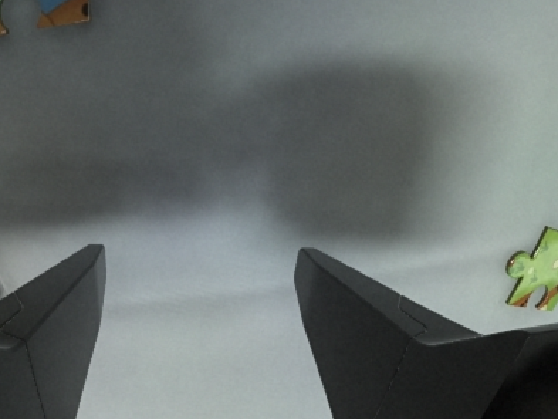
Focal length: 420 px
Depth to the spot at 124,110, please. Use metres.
about 0.117 metres
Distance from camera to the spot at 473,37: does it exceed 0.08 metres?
yes
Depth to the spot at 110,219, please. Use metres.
about 0.131 metres
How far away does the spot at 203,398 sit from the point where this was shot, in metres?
about 0.175 metres
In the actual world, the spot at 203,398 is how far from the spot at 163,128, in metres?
about 0.121 metres
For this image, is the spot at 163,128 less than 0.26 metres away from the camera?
yes
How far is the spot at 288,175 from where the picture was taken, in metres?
about 0.136 metres
